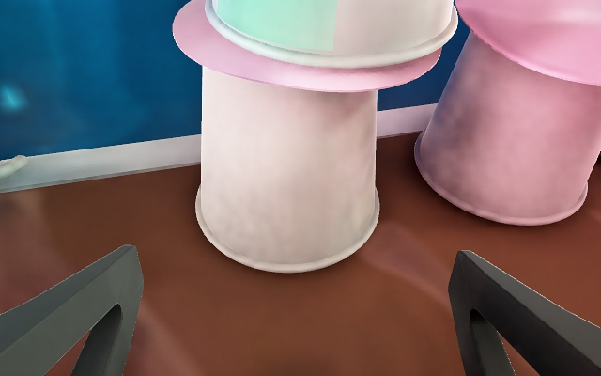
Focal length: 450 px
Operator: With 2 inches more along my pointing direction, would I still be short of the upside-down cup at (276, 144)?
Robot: Nope
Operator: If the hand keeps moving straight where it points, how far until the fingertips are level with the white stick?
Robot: 2.7 inches
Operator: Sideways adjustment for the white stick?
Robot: Left 4.5 inches
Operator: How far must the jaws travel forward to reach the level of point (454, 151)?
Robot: 2.5 inches
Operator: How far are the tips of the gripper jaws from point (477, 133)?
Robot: 3.4 inches
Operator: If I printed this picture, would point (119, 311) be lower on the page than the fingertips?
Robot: Yep
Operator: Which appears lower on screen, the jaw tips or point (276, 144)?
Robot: The jaw tips
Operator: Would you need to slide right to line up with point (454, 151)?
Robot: Yep
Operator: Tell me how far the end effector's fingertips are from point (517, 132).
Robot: 3.5 inches
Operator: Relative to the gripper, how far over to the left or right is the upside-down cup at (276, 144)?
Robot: Left 0.2 inches
